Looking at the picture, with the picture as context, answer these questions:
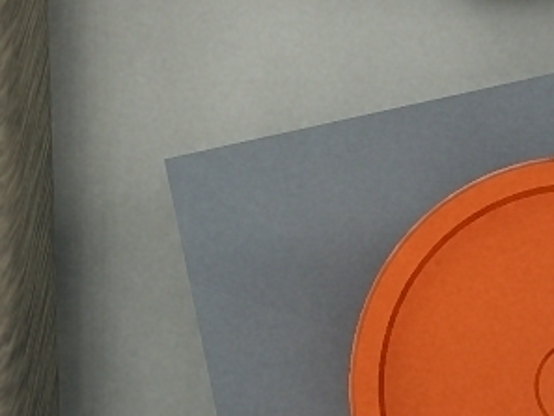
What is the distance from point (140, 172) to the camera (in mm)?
303

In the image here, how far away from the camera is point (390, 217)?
21.6 centimetres

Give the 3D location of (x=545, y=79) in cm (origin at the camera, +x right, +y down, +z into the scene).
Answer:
(4.1, -2.0, 21.7)

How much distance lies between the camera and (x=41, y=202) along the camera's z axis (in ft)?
0.926

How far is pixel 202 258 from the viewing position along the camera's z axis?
8.58 inches

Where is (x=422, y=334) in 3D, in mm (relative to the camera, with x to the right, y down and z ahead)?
(15, 13, 148)

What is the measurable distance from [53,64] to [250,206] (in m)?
0.104

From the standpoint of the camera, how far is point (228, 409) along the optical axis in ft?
0.704

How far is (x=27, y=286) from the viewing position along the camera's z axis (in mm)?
267

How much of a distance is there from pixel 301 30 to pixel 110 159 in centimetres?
4.9

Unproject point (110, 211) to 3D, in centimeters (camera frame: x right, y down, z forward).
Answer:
(-3.5, 0.1, 30.2)

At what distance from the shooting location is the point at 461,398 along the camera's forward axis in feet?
0.483

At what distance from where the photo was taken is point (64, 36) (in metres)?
0.308

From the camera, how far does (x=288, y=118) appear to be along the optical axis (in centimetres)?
30.2

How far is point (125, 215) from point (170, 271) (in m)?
0.015

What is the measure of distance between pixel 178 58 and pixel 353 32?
0.038 metres
